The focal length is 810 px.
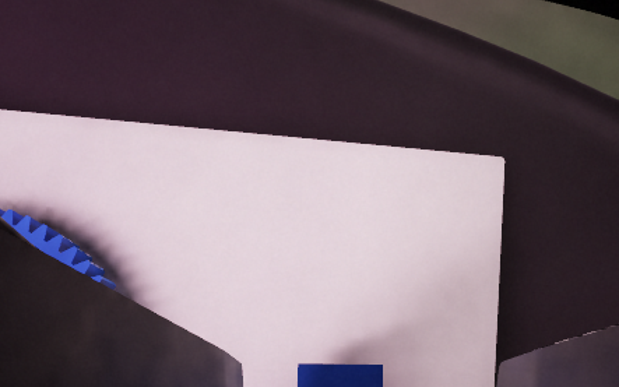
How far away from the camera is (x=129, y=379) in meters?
0.047

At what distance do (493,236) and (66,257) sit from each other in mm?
74

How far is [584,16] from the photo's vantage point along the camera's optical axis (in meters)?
0.968

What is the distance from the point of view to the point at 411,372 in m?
0.139

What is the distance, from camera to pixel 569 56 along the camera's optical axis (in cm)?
95.6

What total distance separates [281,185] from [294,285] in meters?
0.018

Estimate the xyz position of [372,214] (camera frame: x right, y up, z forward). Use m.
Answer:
(0.011, -0.004, 0.146)

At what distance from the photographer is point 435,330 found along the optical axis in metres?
0.141

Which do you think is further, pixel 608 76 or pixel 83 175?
pixel 608 76

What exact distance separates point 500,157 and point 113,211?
0.071 metres

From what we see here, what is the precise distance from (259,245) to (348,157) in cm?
2.3

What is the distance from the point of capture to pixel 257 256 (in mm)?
144

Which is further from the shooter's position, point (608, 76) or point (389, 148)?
point (608, 76)

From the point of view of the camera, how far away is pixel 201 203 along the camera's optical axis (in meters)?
0.147

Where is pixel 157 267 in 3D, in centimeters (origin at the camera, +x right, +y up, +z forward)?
(-2.7, -1.3, 14.4)

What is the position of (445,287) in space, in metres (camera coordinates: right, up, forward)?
(0.024, -0.016, 0.143)

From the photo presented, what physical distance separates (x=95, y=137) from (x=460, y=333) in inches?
2.93

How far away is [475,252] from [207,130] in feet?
0.175

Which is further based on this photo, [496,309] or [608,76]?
[608,76]

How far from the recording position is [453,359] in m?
0.140

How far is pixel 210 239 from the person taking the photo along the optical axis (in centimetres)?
14.5
